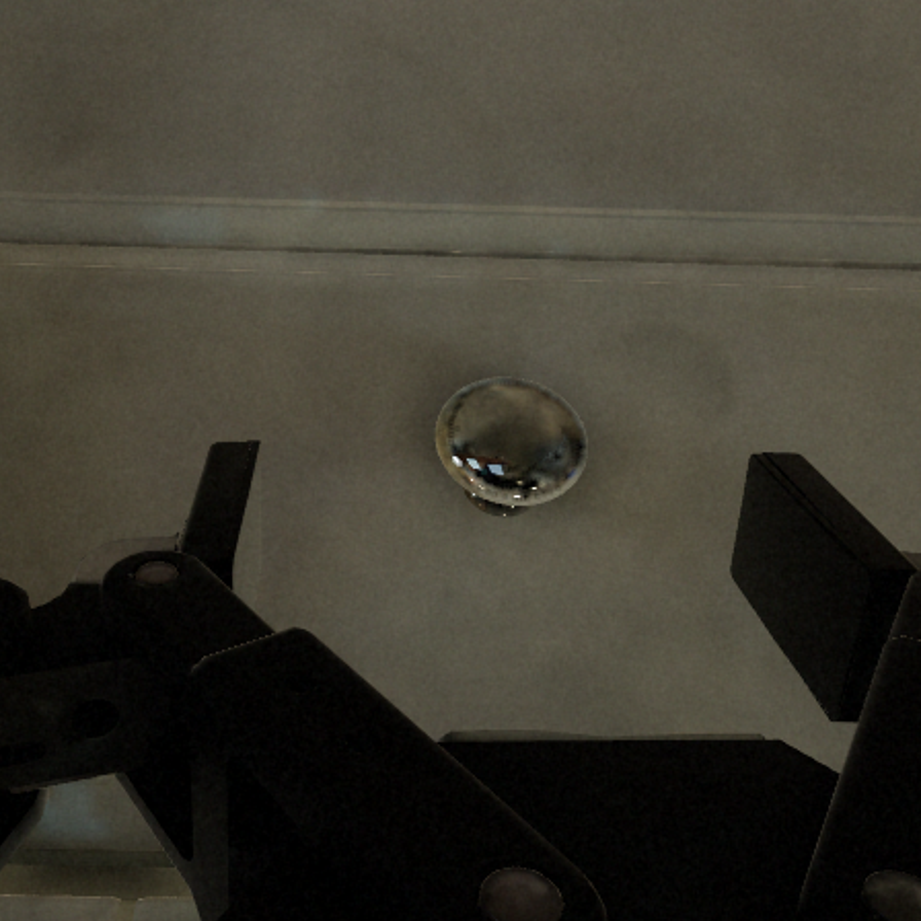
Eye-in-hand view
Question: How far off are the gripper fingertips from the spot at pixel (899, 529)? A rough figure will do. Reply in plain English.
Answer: Close to 11 cm.

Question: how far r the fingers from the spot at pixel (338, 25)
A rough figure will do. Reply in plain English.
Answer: It's 22 cm.

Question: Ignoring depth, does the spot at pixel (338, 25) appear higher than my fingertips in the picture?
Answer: Yes.

